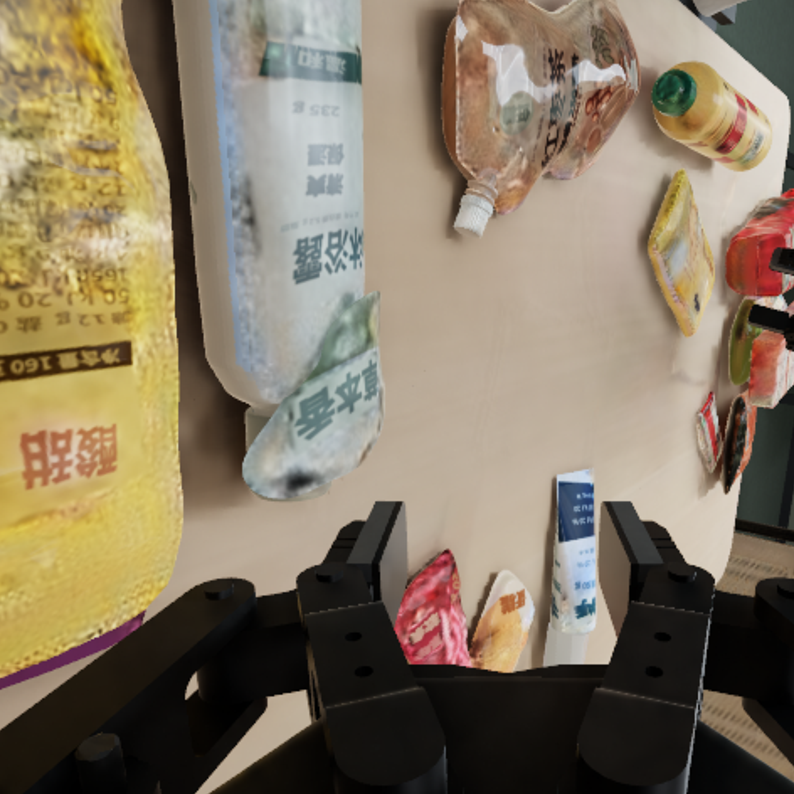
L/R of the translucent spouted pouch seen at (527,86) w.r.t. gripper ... Right.
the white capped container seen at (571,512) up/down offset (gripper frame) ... Down: 14 cm.
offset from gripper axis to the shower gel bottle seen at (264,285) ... Left: 8 cm and up: 5 cm.
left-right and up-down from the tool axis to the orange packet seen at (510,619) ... Right: 1 cm and down: 19 cm.
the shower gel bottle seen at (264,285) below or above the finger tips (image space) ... Above.
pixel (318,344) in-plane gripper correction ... Left: 7 cm and up: 3 cm.
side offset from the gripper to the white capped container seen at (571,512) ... Right: 6 cm.
